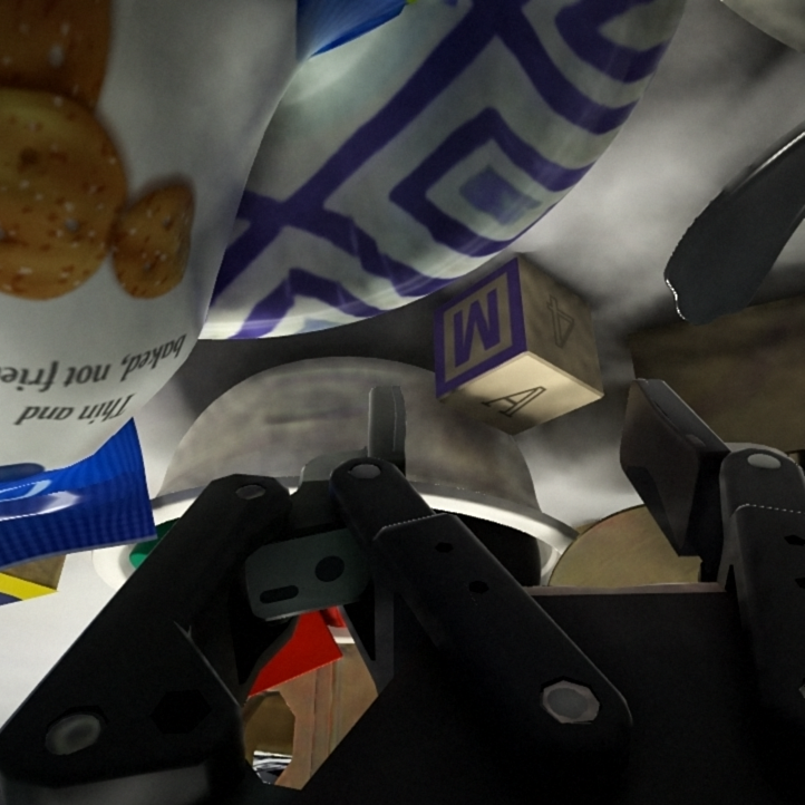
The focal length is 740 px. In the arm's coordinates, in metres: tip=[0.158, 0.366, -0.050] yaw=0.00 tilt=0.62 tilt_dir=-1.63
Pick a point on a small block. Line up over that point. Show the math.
Small block: at (490, 336)
Spot straight below the gripper: (499, 261)
Offset right in the picture ≈ -0.003 m
Offset up in the picture ≈ -0.004 m
Picture right, in the arm's axes = (cos(yaw), sin(yaw)) = (cos(0.00), sin(0.00)) = (1.000, 0.000)
Picture up, in the arm's axes = (-sin(yaw), cos(yaw)) = (0.000, 1.000)
Move = offset right × picture right + offset up × picture up = -0.003 × (1.000, 0.000) + (-0.004) × (0.000, 1.000) = (-0.003, -0.004) m
New position = tip + move = (0.158, 0.366) + (-0.003, -0.004) = (0.155, 0.362) m
Distance to move = √((-0.003)² + (-0.004)²) = 0.005 m
Lined up before moving (within 0.02 m)? 0.005 < 0.02, so yes
